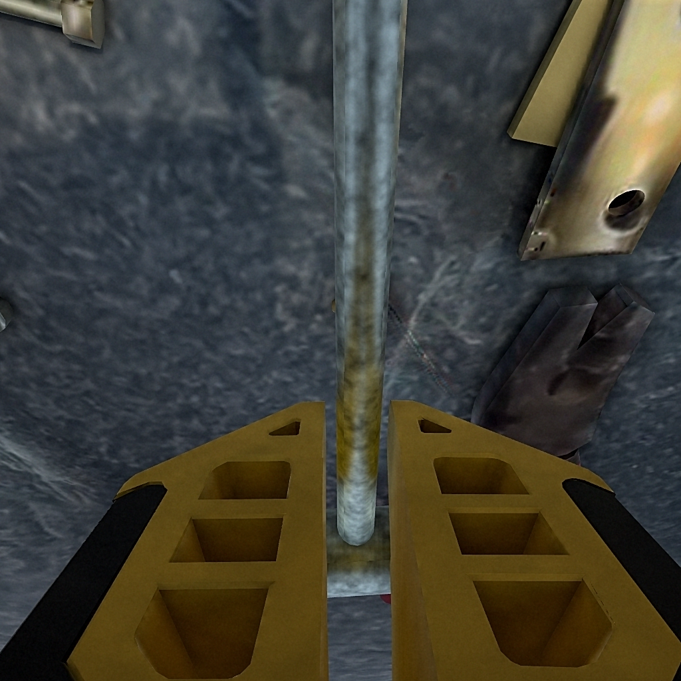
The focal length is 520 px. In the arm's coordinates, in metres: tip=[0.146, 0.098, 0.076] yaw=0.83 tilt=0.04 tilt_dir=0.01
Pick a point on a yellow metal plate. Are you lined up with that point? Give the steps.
Yellow metal plate: at (566, 75)
Going straight down, the gripper lands at: (347, 258)
Gap right in the picture ≈ 0.043 m
Gap up in the picture ≈ 0.045 m
Picture right, in the arm's axes = (cos(yaw), sin(yaw)) = (cos(0.83), sin(0.83)) = (0.675, 0.738)
Picture up, in the arm's axes = (-sin(yaw), cos(yaw)) = (-0.738, 0.675)
Move = gap right × picture right + gap up × picture up = 0.043 × (0.675, 0.738) + 0.045 × (-0.738, 0.675) = (-0.004, 0.062) m
New position = tip + move = (0.146, 0.098) + (-0.004, 0.062) = (0.142, 0.160) m
Length of the move = √((-0.004)² + 0.062²) = 0.062 m
Lined up (within 0.02 m)? 0.062 ≥ 0.02, so no
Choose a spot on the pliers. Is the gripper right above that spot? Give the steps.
Pliers: at (541, 384)
Going straight down, the gripper lands at: (347, 258)
Gap right in the picture ≈ 0.059 m
Gap up in the picture ≈ -0.039 m
Picture right, in the arm's axes = (cos(yaw), sin(yaw)) = (cos(0.83), sin(0.83)) = (0.675, 0.738)
Picture up, in the arm's axes = (-sin(yaw), cos(yaw)) = (-0.738, 0.675)
Move = gap right × picture right + gap up × picture up = 0.059 × (0.675, 0.738) + (-0.039) × (-0.738, 0.675) = (0.069, 0.017) m
New position = tip + move = (0.146, 0.098) + (0.069, 0.017) = (0.215, 0.115) m
Length of the move = √(0.069² + 0.017²) = 0.071 m
Lined up (within 0.02 m)? 0.071 ≥ 0.02, so no
